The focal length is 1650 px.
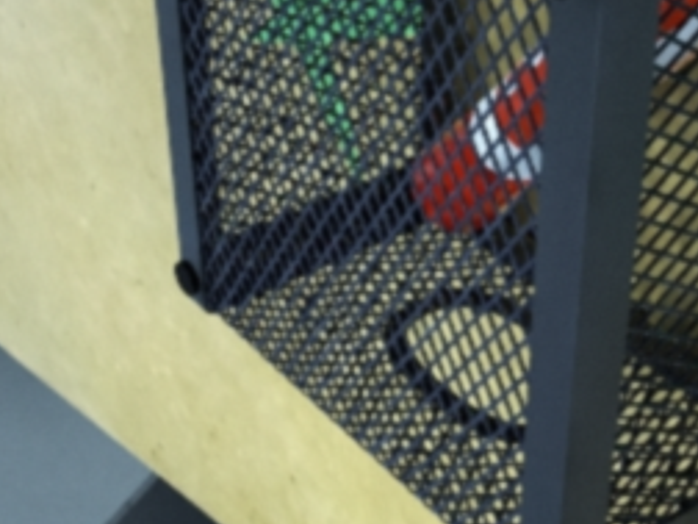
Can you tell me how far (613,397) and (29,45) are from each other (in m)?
0.32

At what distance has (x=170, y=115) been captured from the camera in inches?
10.76

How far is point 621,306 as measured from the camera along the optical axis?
0.20 metres

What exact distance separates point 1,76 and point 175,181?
0.25 meters

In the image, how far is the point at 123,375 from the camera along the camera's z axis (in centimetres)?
52.6

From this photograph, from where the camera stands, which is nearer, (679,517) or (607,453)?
(607,453)

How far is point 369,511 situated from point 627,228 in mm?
228

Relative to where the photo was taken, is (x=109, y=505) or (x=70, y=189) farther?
(x=109, y=505)

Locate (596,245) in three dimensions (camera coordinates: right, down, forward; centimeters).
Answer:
(2.9, -0.2, 19.2)

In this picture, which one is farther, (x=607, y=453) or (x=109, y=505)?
(x=109, y=505)

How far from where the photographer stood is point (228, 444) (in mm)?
473

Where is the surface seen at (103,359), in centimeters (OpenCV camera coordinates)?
(-7.9, 3.1, 53.6)

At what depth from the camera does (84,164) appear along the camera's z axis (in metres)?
0.49

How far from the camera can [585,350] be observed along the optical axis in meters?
0.20

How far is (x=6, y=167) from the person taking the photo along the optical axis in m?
0.55

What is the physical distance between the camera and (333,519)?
43.1 centimetres

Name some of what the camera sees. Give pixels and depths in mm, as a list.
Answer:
- black mesh box (583,347): 200 mm
